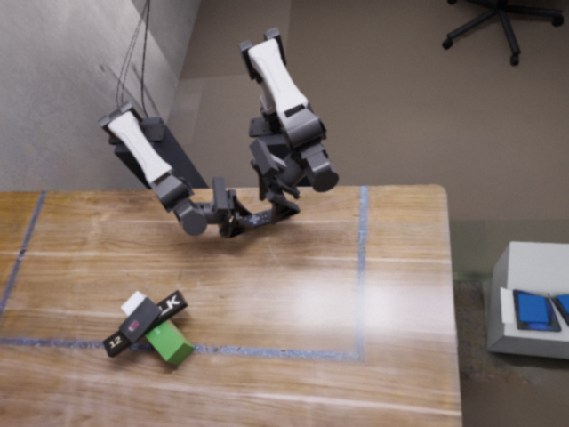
The green box at (177, 344) has a depth from the camera of 1.06 metres.
Of the black box at (170, 306) and the point at (518, 280), the camera is closer to the black box at (170, 306).
With the black card holder at (141, 317) set to zero depth, the point at (68, 161) sits at 0.80 metres.
In this image, the depth of the point at (224, 164) is roughly 2.46 metres.
From the point at (90, 258) to the black card holder at (141, 317) it is 0.35 metres.
Judging by eye, the point at (90, 258) is 1.31 metres from the camera.
